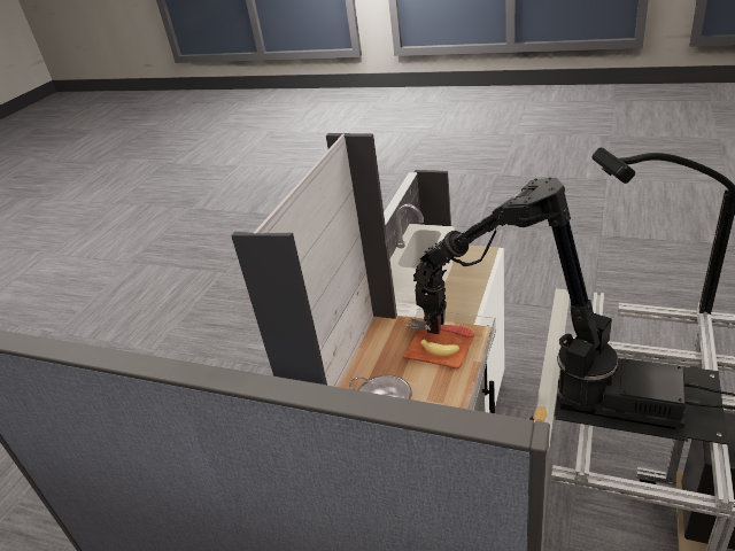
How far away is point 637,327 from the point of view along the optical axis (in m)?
2.06

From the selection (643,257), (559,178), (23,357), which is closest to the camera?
(23,357)

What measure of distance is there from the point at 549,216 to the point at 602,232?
180.2 centimetres

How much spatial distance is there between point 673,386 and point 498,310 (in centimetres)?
74.9

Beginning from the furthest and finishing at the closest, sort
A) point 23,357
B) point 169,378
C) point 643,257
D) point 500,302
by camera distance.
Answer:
point 643,257 → point 500,302 → point 23,357 → point 169,378

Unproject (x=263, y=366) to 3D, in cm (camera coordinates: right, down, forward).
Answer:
(-35.9, 31.5, 214.2)

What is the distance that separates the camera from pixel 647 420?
98.5cm

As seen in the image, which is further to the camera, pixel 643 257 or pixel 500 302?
pixel 643 257

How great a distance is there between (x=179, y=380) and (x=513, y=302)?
1581mm

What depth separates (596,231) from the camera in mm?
2555

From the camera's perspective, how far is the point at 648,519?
59.29 inches

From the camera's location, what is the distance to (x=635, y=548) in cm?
145.2

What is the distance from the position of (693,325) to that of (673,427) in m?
1.20

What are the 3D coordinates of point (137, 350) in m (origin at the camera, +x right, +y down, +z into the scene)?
(-0.857, 0.280, 2.308)

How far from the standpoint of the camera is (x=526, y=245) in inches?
100.01

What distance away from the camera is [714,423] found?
3.225 feet

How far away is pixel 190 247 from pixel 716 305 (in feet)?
7.12

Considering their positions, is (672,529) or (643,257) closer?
(672,529)

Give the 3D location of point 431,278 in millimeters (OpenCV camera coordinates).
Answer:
(117, 5, 1140)

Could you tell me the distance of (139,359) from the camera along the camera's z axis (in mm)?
936

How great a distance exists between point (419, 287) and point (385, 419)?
0.43 meters

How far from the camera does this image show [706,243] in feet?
7.83

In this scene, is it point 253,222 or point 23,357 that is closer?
point 23,357
